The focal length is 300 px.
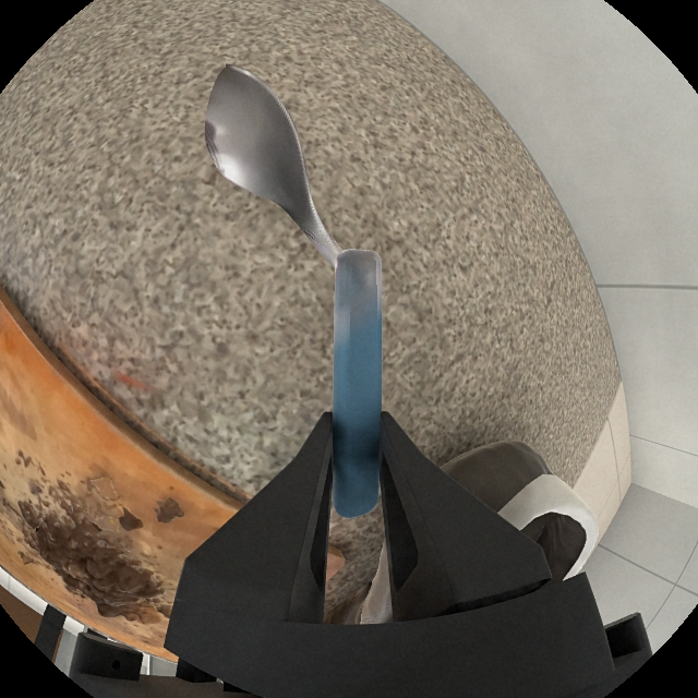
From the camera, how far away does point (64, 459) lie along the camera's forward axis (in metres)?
0.101

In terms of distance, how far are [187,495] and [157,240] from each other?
0.134 m

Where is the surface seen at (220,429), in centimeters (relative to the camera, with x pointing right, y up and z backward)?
(-6.9, -4.3, -14.6)

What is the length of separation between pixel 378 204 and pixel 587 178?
223 mm

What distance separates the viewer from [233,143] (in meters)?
0.080

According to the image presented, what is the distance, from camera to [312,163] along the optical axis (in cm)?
14.6

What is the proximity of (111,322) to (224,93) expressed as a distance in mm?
119

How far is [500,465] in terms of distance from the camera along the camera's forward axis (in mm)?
163

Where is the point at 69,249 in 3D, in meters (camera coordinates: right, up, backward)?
(-0.149, 0.053, -0.102)

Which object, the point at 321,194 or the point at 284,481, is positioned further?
the point at 321,194

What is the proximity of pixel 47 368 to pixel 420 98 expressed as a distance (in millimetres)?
297

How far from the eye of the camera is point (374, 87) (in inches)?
5.99

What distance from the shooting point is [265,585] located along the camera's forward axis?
0.109ft

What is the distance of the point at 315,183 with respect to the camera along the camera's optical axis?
0.149m

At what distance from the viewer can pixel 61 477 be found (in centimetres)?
10.0

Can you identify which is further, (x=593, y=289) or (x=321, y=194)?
(x=593, y=289)

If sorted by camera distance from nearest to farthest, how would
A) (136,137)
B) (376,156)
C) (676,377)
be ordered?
(136,137) < (376,156) < (676,377)
